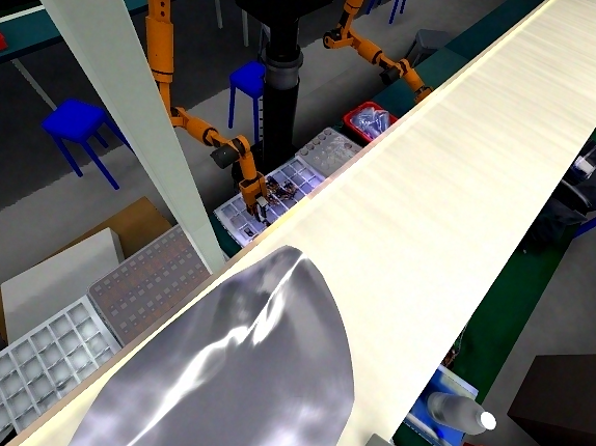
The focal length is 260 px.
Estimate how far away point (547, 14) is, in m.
1.07
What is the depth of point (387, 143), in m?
0.70
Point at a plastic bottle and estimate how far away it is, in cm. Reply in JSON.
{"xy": [470, 421], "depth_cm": 57.7}
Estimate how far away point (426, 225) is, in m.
0.60
